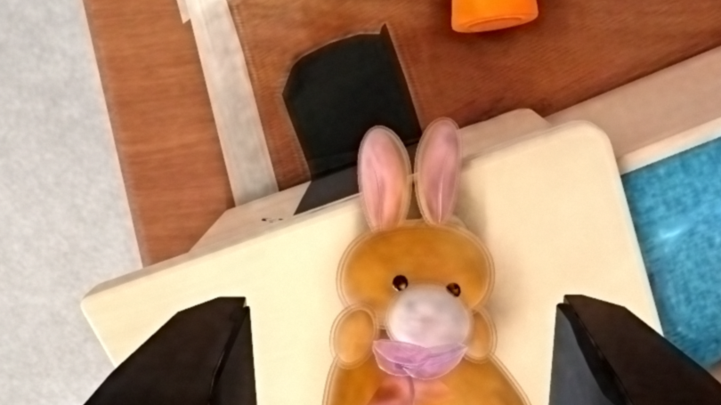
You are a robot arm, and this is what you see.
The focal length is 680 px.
1. How big a vertical shift, in the tool frame, aims the gripper at the spot at pixel (169, 36)?
A: up 43 mm
B: down 43 mm
A
2. remaining TCP advance to the brown rabbit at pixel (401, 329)?
A: 16 mm
B: 29 mm
C: 52 mm
D: 91 mm
B
3. Is the gripper's aim off the spot at pixel (516, 271) by no more than 20 mm?
A: No
B: Yes
A
4. On which side, left or right, of the fingers is the spot at pixel (169, 36)?
A: left
B: right
A
